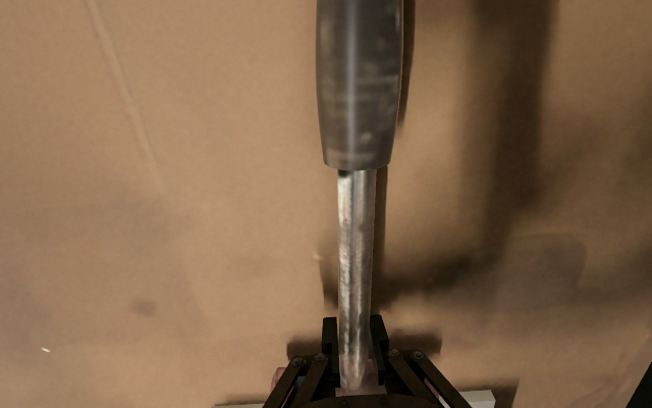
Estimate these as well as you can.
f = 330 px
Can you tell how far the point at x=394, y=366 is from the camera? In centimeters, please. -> 13.9cm
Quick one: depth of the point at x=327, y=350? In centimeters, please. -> 15.7cm
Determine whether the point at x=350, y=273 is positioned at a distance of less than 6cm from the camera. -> no
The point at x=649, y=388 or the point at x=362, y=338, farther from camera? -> the point at x=649, y=388
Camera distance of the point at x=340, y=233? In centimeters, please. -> 13.3cm
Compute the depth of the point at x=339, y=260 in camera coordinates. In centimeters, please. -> 14.0cm
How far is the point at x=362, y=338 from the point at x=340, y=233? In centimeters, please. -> 5.9cm
